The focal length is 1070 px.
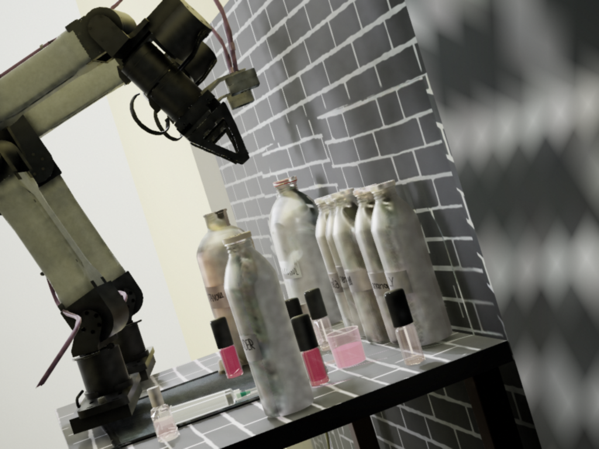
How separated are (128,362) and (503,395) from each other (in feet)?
2.397

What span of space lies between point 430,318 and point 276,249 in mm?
492

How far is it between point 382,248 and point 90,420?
447 millimetres

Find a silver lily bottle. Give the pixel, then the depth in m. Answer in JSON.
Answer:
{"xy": [404, 254], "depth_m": 1.358}

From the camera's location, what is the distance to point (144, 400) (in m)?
1.611

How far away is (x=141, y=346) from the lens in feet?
5.881

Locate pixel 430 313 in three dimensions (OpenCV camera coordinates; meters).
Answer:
(0.167, 0.113, 1.361)

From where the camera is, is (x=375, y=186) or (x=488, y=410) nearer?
(x=488, y=410)

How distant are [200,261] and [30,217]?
28.8 cm

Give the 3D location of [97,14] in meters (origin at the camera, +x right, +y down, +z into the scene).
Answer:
(-0.267, -0.279, 1.421)

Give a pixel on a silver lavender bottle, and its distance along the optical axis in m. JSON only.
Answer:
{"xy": [252, 312], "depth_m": 1.212}

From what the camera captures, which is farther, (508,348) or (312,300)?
(312,300)

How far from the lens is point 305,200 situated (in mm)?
1783

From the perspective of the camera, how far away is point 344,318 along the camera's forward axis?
164.7 centimetres

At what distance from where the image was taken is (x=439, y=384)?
123.1cm

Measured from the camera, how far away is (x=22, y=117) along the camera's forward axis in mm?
1728

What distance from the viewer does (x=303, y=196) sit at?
1.790 metres

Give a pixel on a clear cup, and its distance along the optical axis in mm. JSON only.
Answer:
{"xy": [353, 353], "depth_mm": 1389}

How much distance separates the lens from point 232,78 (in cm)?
143.0

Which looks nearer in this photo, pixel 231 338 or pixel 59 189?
pixel 231 338
